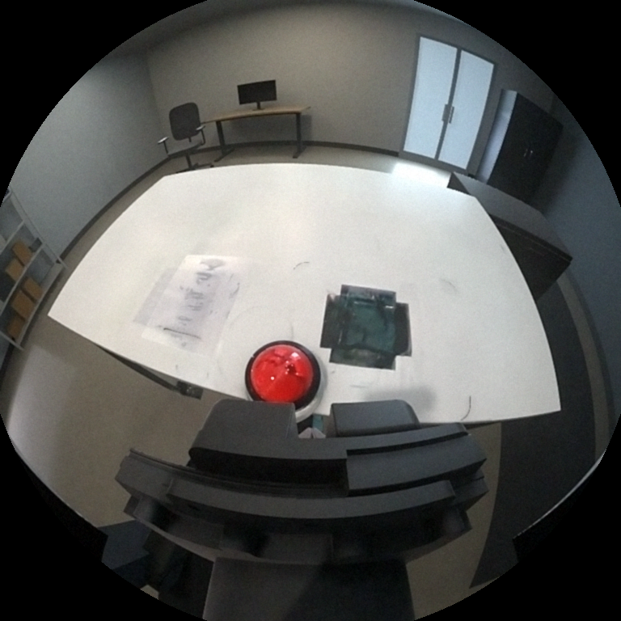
Looking at this photo, is the spot at (x=304, y=367) farther from the camera than the spot at (x=102, y=407)? no
Give the depth of the spot at (x=526, y=433) relative to the camera. Use a full sentence. In this image, the depth of the spot at (x=526, y=433) is roughly 76.1 cm.
depth of the spot at (x=408, y=313)
Use a full sentence. Looking through the camera, the spot at (x=408, y=313) is about 37.7 cm away.
Is the spot at (x=166, y=283) nearer to the point the photo was taken from than the spot at (x=178, y=444)? yes
Depth estimate for the spot at (x=196, y=405), please. Use a full sentence. The distance from the camera to the spot at (x=196, y=405) is 96.2 cm.
